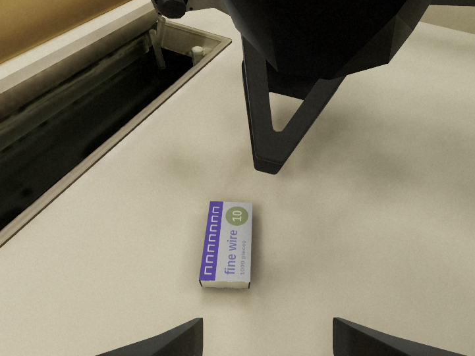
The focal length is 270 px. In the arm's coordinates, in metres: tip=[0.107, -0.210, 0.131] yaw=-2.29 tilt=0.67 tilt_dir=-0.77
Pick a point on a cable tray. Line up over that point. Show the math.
Cable tray: at (31, 83)
Going straight down, the gripper lands at: (260, 344)
Gap right in the image ≈ -0.181 m
Gap up in the image ≈ 0.169 m
Image right, in the arm's axes = (cos(yaw), sin(yaw)) = (cos(-2.29), sin(-2.29)) = (-0.659, -0.752)
Image up, in the arm's axes = (-sin(yaw), cos(yaw)) = (0.752, -0.659)
Move = gap right × image right + gap up × image up = -0.181 × (-0.659, -0.752) + 0.169 × (0.752, -0.659) = (0.246, 0.025) m
Target = tip + move = (0.107, -0.210) + (0.246, 0.025) = (0.353, -0.185) m
Length of the move = √(0.246² + 0.025²) = 0.247 m
Lined up already (within 0.02 m)? 0.247 ≥ 0.02, so no
